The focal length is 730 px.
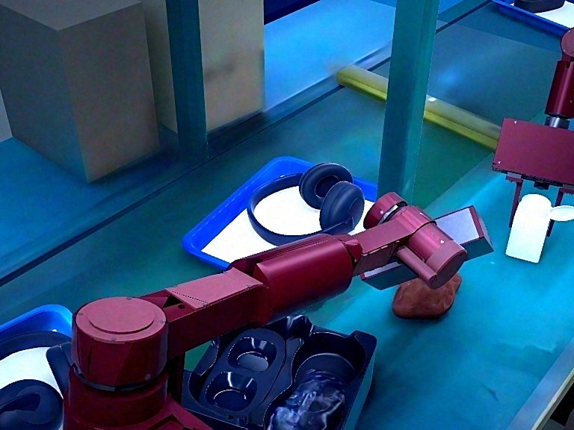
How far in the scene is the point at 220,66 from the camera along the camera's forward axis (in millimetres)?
1461

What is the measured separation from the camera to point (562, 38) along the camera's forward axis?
3.798 feet

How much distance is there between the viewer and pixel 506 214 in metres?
1.284

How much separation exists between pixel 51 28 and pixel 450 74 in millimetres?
943

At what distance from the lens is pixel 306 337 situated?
956 mm

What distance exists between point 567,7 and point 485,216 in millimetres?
1079

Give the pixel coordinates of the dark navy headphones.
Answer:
[326, 188]

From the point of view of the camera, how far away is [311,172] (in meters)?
1.253

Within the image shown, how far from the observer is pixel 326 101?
1619mm

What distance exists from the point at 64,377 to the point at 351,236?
43.0cm

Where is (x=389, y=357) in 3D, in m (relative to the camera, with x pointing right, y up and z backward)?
(0.142, -0.200, -1.015)

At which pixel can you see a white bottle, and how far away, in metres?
(537,213), 1.131 metres

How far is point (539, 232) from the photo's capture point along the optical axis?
114.3 centimetres

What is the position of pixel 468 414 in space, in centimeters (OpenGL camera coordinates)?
(23.4, -25.8, -93.8)

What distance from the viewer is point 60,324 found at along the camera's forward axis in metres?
1.041

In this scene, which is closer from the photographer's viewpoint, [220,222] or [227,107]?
[220,222]

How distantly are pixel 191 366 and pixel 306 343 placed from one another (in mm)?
168

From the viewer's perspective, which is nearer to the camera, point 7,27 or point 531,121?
point 7,27

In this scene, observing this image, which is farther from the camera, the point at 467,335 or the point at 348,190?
the point at 348,190
